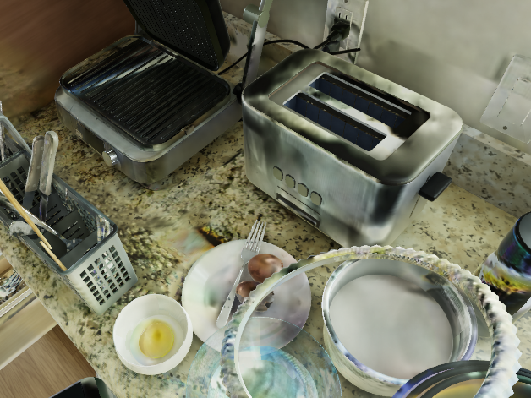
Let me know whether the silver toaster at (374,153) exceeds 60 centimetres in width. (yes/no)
no
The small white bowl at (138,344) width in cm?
11.3 centimetres
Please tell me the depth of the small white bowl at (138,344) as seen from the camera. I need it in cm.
62.4 centimetres
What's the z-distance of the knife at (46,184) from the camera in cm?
64.8 centimetres
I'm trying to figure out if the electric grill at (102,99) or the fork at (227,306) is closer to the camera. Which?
the fork
